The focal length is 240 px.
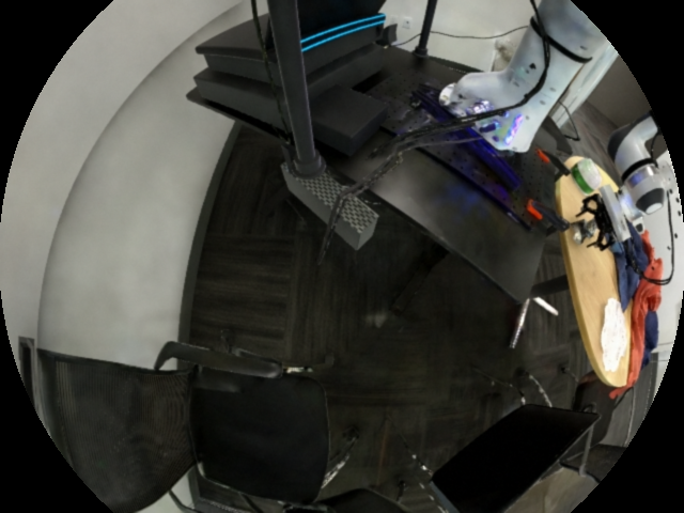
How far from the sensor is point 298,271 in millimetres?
1142

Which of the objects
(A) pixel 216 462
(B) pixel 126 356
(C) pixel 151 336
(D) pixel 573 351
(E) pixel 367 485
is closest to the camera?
(A) pixel 216 462

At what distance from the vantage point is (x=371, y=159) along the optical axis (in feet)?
1.303

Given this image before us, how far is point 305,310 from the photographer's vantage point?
1.085m

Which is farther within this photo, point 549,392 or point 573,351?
point 573,351

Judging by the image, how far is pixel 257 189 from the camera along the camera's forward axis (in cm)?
128.9

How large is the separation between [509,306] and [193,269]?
175.4 centimetres

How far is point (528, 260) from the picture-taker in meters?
0.341

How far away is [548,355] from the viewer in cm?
98.5

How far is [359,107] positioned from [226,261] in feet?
3.461

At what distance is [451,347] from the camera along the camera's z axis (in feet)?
3.377

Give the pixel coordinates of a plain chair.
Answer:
(482, 475)

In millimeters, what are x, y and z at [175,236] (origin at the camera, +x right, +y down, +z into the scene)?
(-790, -94, 931)

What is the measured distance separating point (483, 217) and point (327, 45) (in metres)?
0.455

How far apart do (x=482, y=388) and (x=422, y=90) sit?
51.93 inches

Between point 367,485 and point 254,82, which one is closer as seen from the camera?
point 254,82

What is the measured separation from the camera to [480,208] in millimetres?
370

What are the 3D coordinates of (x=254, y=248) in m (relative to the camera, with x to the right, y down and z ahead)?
(-0.454, -0.042, 1.177)
